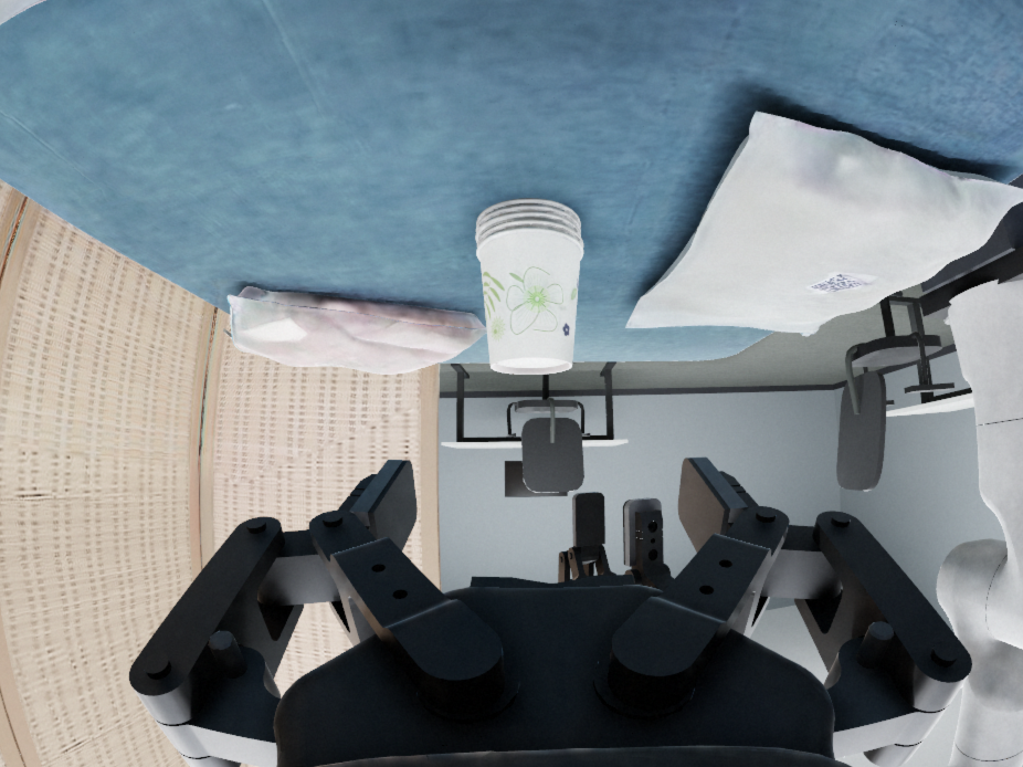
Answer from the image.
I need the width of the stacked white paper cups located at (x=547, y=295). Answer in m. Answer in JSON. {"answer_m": 0.059}
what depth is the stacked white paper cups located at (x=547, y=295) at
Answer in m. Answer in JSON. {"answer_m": 0.282}
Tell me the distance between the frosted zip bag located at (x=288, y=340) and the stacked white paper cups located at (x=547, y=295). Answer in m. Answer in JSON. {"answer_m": 0.297}
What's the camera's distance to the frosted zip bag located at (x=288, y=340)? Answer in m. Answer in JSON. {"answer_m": 0.427}
